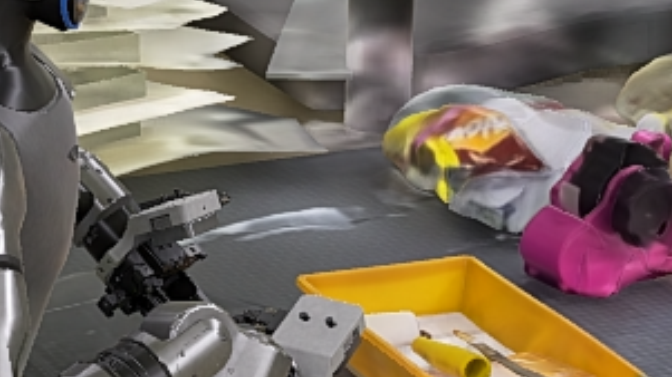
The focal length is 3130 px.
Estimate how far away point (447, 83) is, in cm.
322.7
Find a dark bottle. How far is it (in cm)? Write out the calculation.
Position in the image: (376, 63)
Endpoints: (348, 25), (412, 27)
Size in the image = sqrt((412 - 348)^2 + (27 - 25)^2) = 64 px
True size ≈ 6.3 cm
Depth = focal length * true size / size in the image = 3130 * 6.3 / 64 = 308.1 cm
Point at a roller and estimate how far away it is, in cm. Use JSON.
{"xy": [461, 364], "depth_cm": 234.8}
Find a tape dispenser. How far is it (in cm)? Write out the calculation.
Position in the image: (641, 201)
Endpoints: (624, 138), (649, 278)
Size in the image = sqrt((649 - 624)^2 + (278 - 138)^2) = 142 px
True size ≈ 12.5 cm
Depth = focal length * true size / size in the image = 3130 * 12.5 / 142 = 275.5 cm
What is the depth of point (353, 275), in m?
2.54
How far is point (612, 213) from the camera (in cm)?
264.8
